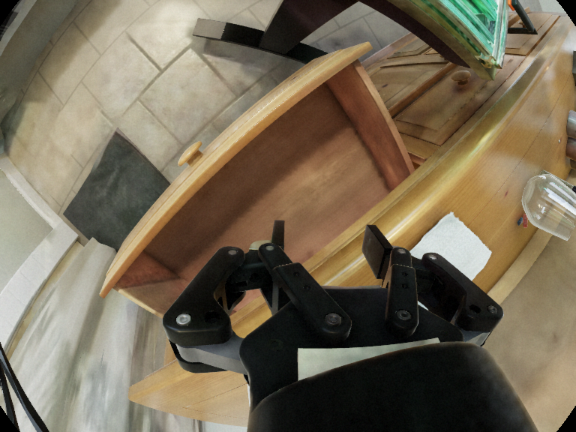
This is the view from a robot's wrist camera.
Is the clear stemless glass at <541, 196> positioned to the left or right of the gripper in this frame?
Right
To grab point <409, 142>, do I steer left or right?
Right
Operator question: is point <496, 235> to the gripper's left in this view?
No
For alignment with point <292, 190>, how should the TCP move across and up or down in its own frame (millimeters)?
Left 22mm / down 43mm
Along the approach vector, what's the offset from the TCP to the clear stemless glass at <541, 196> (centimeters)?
5.3cm
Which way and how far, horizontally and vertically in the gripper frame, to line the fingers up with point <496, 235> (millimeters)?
Right 307mm / down 58mm
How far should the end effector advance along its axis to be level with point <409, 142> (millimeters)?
229mm
